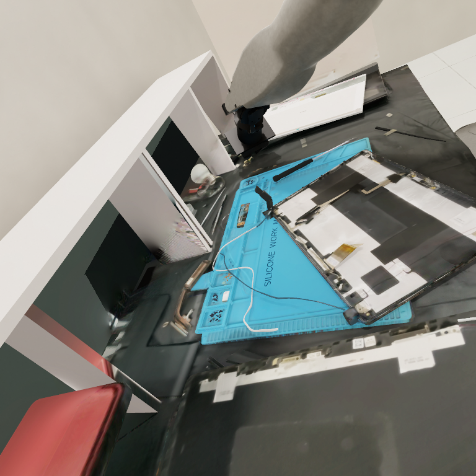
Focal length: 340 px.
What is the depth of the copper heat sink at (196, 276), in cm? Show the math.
Real size ≈ 6.8 cm
Edges: (187, 288), (209, 260)
Apparent size = sqrt((209 - 187)^2 + (288 - 260)^2) = 36 px
Depth = focal length * real size / apparent size = 340 * 6.8 / 36 = 64.2 cm
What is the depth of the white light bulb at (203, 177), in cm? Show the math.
Real size ≈ 6.3 cm
Edges: (193, 167), (209, 184)
Apparent size = sqrt((209 - 193)^2 + (184 - 167)^2) = 23 px
Depth = focal length * real size / apparent size = 340 * 6.3 / 23 = 93.1 cm
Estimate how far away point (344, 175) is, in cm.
65.2
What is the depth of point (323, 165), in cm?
71.7
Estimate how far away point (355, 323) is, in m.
0.418
